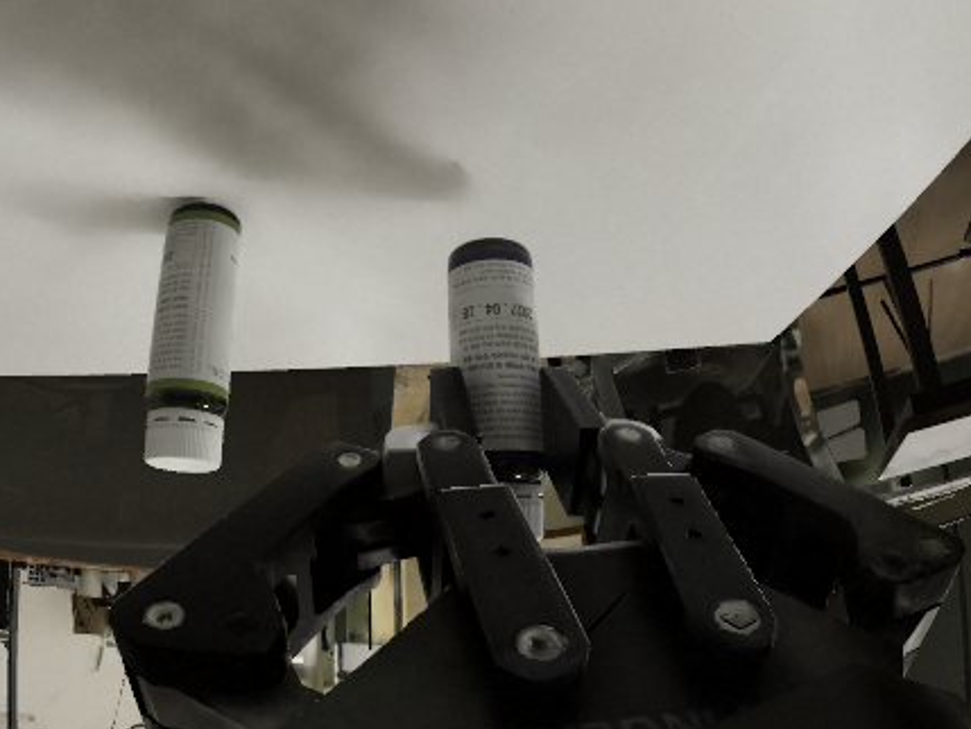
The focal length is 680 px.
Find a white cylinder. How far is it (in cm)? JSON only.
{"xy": [184, 313], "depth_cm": 18.3}
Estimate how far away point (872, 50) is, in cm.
13.7
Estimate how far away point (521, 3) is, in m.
0.134
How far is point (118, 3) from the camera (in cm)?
12.9
